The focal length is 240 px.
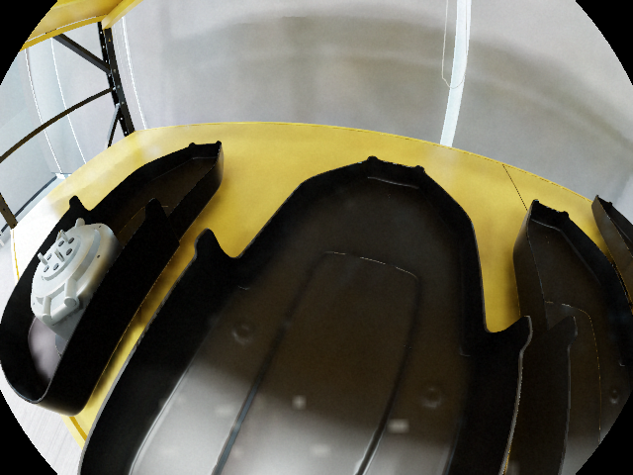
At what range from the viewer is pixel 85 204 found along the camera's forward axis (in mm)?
258

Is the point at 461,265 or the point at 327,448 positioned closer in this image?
the point at 327,448

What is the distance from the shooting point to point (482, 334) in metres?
0.086

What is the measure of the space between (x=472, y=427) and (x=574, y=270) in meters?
0.193

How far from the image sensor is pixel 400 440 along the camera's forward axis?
77 millimetres

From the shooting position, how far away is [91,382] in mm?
75

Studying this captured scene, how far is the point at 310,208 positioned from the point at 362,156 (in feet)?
0.460

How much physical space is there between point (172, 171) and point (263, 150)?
126 mm

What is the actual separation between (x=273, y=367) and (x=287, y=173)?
204mm

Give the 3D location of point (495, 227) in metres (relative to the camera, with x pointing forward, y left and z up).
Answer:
(0.188, -0.171, 0.010)

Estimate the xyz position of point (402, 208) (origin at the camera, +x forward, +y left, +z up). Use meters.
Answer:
(0.195, -0.072, 0.025)

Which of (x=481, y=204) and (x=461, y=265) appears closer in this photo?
(x=461, y=265)

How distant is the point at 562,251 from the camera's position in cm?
14.6

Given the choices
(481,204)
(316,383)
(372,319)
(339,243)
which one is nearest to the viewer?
(316,383)

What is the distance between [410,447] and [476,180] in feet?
0.941

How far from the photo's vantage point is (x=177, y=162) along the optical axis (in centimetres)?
26.6

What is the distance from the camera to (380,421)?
0.086 metres

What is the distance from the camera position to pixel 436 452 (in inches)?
2.61

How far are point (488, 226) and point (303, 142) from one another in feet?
0.847

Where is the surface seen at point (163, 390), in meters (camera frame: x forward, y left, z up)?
(0.084, 0.073, -0.073)

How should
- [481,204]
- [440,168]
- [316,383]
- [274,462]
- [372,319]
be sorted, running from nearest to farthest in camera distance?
[274,462]
[316,383]
[372,319]
[481,204]
[440,168]

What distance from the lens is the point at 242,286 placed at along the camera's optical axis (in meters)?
0.135

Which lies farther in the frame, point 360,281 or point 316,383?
point 360,281
